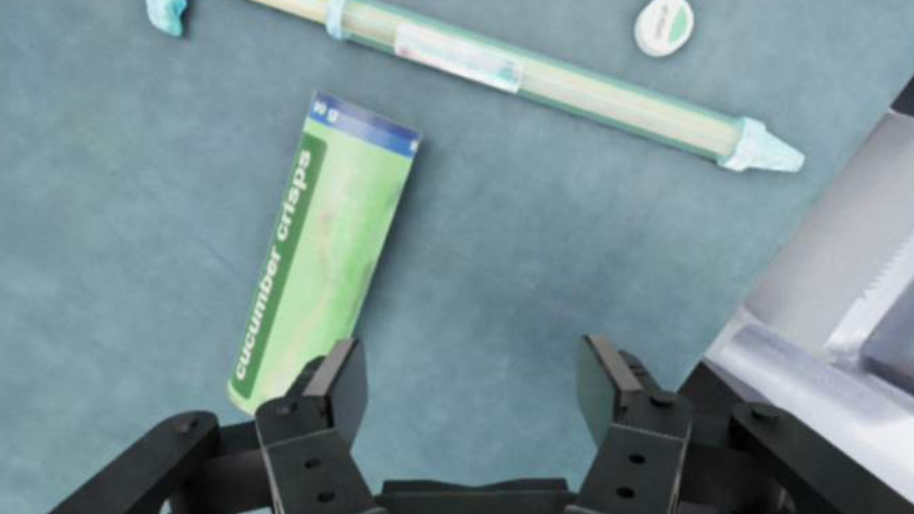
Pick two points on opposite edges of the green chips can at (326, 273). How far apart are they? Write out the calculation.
True size ≈ 6.3 cm
Endpoints: (267, 252), (367, 288)
Size in pixels = √((367 - 267)² + (288 - 252)²) = 106 px
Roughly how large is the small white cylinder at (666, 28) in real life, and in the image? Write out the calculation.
True size ≈ 3.0 cm
Endpoints: (645, 7), (682, 44)
Size in pixels = √((682 - 645)² + (44 - 7)²) = 52 px
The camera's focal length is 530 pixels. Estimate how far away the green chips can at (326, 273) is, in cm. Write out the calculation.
Depth = focal length × true size / size in pixels = 530 × 6.3 / 106 = 31.5 cm
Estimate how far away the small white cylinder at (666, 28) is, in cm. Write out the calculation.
Depth = focal length × true size / size in pixels = 530 × 3.0 / 52 = 30.6 cm
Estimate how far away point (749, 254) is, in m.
0.36
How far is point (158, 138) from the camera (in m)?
0.36
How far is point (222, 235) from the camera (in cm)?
37.8
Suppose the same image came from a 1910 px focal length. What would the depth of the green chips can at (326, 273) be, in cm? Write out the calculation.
Depth = focal length × true size / size in pixels = 1910 × 6.3 / 106 = 113.5 cm
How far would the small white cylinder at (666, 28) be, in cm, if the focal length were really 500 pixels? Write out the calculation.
Depth = focal length × true size / size in pixels = 500 × 3.0 / 52 = 28.8 cm
